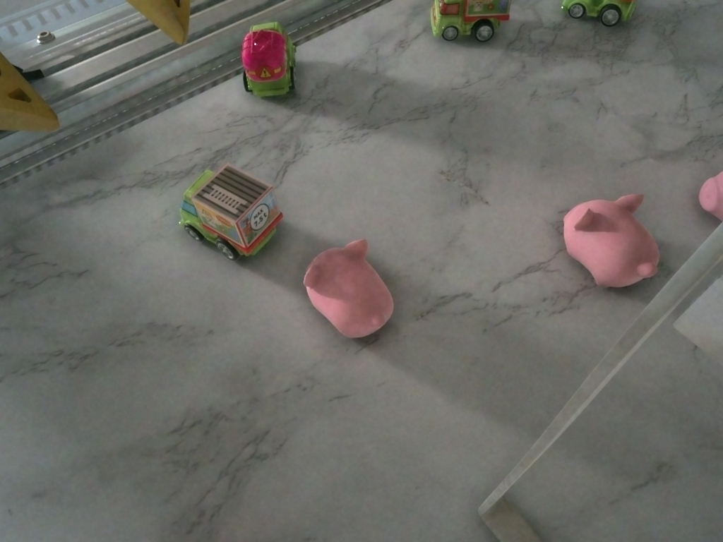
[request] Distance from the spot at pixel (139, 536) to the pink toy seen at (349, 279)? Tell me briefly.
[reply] About 13 cm, straight-line.
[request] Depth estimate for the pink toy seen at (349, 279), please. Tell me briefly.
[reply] Estimated at 22 cm.
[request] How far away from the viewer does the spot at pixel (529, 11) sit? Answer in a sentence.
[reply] It's about 37 cm away.
